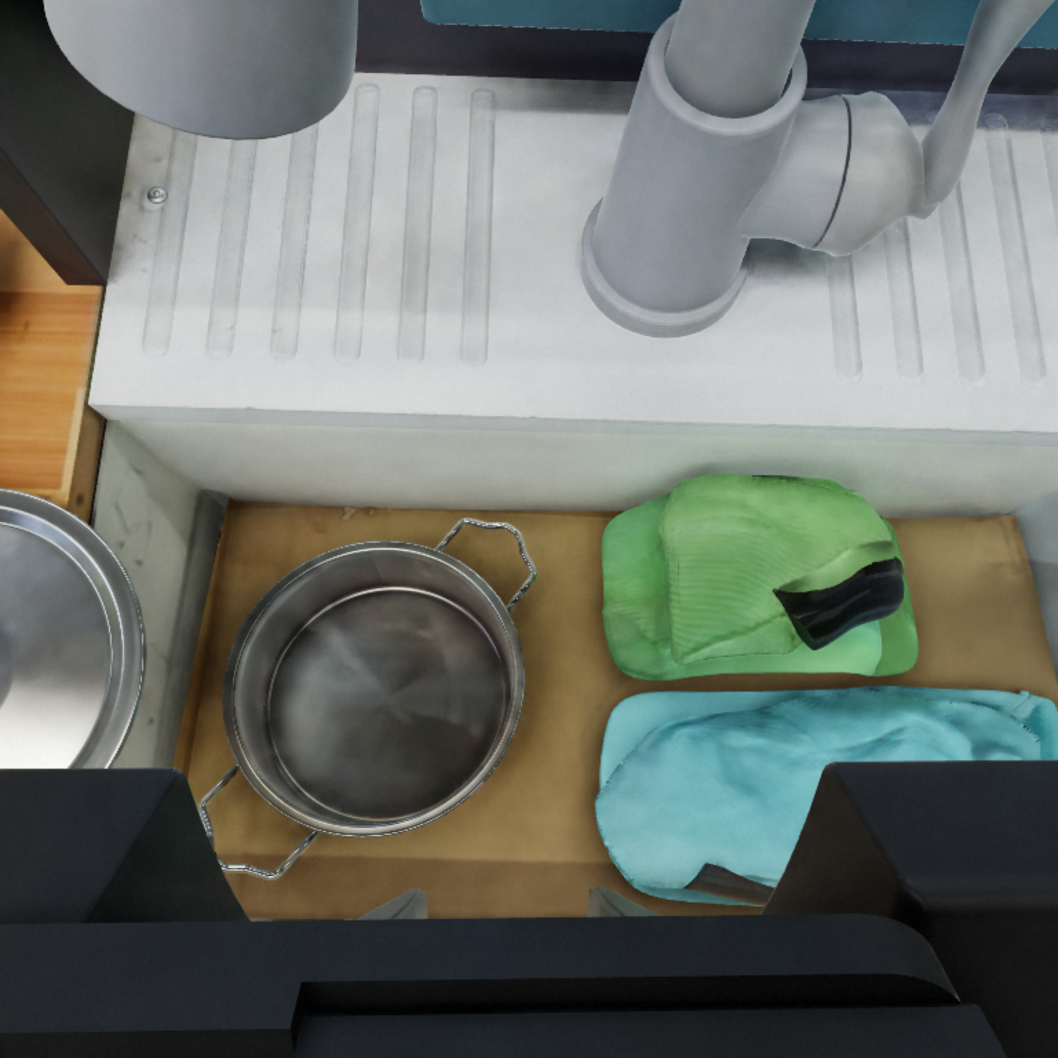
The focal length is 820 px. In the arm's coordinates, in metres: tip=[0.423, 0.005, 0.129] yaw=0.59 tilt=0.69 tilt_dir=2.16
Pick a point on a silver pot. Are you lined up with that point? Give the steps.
Silver pot: at (354, 701)
Going straight down, the gripper lands at: (506, 829)
Gap right in the image: about -0.055 m
Gap up in the image: about 0.044 m
Image right, in the arm's axes = (cos(yaw), sin(yaw)) = (cos(0.59), sin(0.59)) = (0.831, 0.556)
Image up, in the arm's axes = (-sin(yaw), cos(yaw)) = (-0.556, 0.831)
Move = gap right * image right + gap up * image up = -0.055 * (0.831, 0.556) + 0.044 * (-0.556, 0.831) = (-0.070, 0.006) m
Goal = tip + move = (0.423, 0.005) + (-0.070, 0.006) = (0.353, 0.011) m
Length of the move = sqrt((-0.070)^2 + 0.006^2) = 0.070 m
Lined up (within 0.02 m)? 0.070 >= 0.02, so no
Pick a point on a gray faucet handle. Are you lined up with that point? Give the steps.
Gray faucet handle: at (883, 171)
Going straight down, the gripper lands at: (506, 829)
Gap right in the image: about 0.085 m
Gap up in the image: about 0.155 m
Image right, in the arm's axes = (cos(yaw), sin(yaw)) = (cos(0.59), sin(0.59)) = (0.831, 0.556)
Image up, in the arm's axes = (-sin(yaw), cos(yaw)) = (-0.556, 0.831)
Move = gap right * image right + gap up * image up = 0.085 * (0.831, 0.556) + 0.155 * (-0.556, 0.831) = (-0.016, 0.176) m
Goal = tip + move = (0.423, 0.005) + (-0.016, 0.176) = (0.407, 0.181) m
Length of the move = sqrt((-0.016)^2 + 0.176^2) = 0.177 m
Lined up (within 0.02 m)? 0.177 >= 0.02, so no
